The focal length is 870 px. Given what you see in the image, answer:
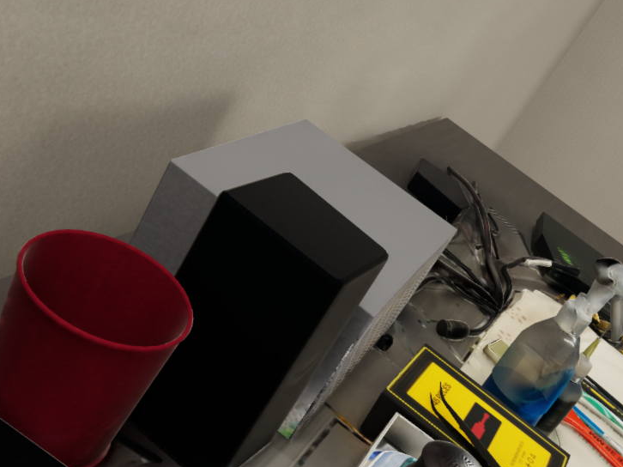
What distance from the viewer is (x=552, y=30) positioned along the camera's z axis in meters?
1.87

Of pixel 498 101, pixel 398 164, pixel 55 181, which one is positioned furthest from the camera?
pixel 498 101

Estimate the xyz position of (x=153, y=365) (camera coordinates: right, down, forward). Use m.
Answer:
(-0.077, 0.065, 0.426)

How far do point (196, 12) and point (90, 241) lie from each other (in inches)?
9.03

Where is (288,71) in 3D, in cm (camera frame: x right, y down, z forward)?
(-2.1, -15.1, 83.3)

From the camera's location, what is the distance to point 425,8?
1051 millimetres

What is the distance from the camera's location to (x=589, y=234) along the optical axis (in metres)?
1.37

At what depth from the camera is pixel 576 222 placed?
4.556ft

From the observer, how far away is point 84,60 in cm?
55.5

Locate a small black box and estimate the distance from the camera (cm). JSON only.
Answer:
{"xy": [426, 184], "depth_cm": 107.9}

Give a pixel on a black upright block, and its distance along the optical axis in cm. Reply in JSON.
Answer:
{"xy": [219, 384], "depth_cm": 47.7}

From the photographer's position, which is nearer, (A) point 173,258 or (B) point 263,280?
(B) point 263,280

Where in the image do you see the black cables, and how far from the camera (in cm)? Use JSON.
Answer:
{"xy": [458, 281], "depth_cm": 89.2}

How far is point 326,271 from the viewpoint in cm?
43.8

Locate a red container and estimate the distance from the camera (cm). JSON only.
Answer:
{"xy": [87, 325], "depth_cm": 49.3}

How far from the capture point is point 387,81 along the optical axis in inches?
43.89

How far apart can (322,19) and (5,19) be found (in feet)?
1.29

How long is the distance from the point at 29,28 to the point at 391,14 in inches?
21.49

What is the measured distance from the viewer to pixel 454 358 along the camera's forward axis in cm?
78.8

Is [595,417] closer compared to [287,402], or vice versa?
[287,402]

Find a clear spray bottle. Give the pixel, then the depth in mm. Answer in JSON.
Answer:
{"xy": [540, 373], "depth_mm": 664}

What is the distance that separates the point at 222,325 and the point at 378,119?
0.77 metres
